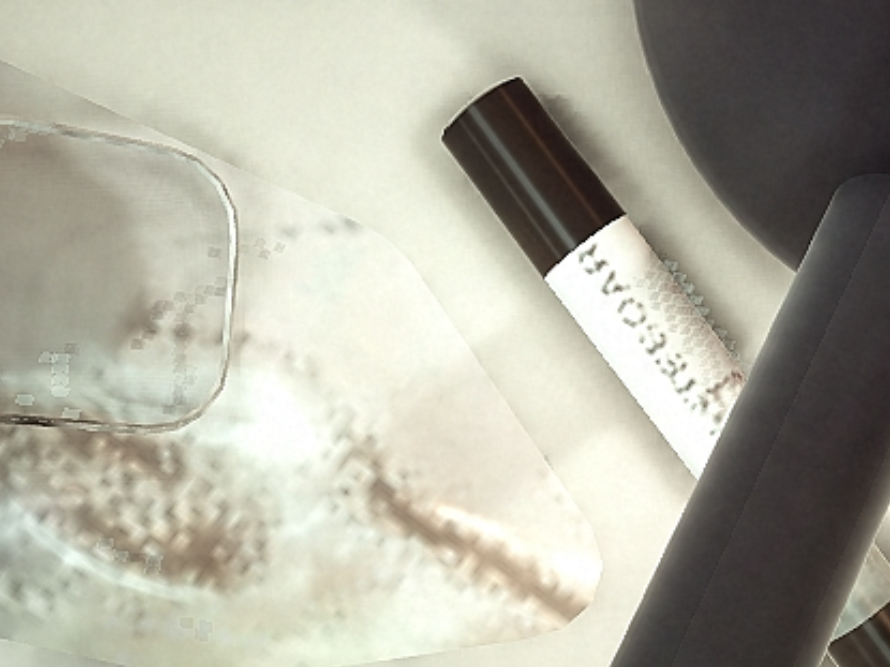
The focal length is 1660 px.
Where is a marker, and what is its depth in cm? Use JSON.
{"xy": [528, 183], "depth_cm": 27.2}
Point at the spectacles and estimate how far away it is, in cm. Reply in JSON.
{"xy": [24, 245], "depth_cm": 25.2}
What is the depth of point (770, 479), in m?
0.179
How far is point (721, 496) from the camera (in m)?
0.178
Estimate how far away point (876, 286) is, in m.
0.213
